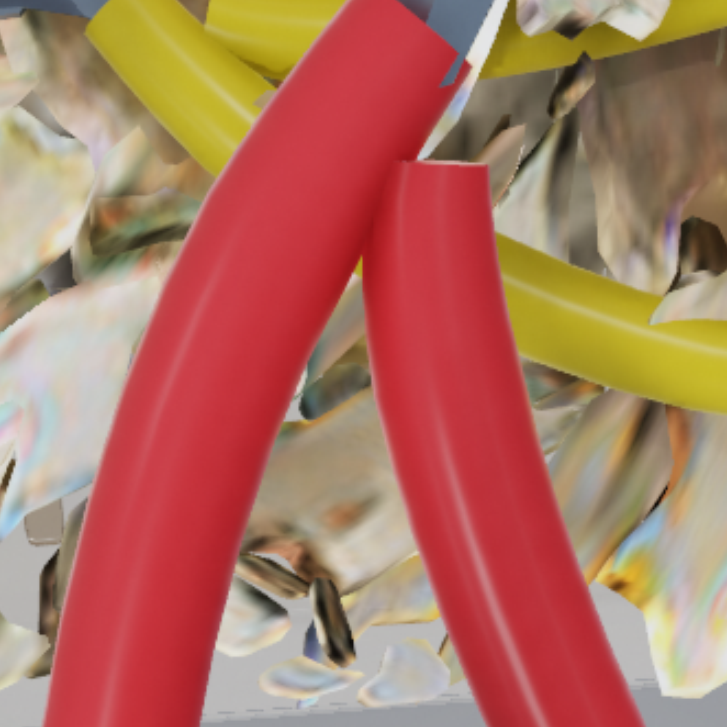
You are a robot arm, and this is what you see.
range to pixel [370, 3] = 4.4 inches
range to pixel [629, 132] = 8.1 inches
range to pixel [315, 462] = 8.6 inches
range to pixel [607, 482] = 8.2 inches
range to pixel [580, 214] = 8.5 inches
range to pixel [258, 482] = 4.6 inches
